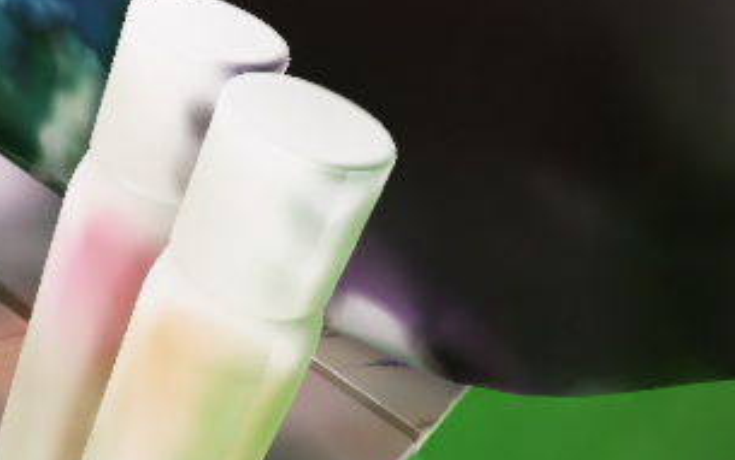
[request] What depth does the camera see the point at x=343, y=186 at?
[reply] 0.139 m
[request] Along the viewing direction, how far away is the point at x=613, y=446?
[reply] 0.895 m
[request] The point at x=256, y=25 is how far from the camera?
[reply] 0.174 m
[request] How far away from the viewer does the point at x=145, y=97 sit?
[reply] 0.159 m
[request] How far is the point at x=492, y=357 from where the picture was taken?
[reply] 0.377 m
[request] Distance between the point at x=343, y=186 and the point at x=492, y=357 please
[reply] 0.249 m
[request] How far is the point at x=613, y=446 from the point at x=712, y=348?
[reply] 0.485 m
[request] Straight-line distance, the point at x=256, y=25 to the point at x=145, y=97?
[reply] 0.026 m
